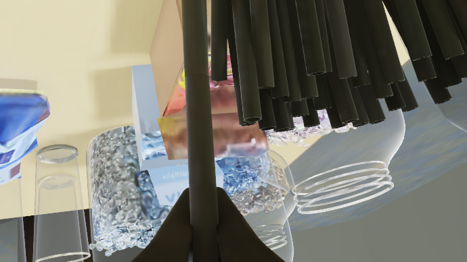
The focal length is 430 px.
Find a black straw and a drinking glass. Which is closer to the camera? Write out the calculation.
Black straw: at (260, 30), depth ≈ 14.1 cm
Drinking glass: at (55, 225), depth ≈ 52.5 cm
Compare the depths: 14.1 < 52.5
Closer to the camera: black straw
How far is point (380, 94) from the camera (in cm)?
15.1
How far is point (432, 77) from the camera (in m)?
0.15
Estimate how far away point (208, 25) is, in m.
0.33
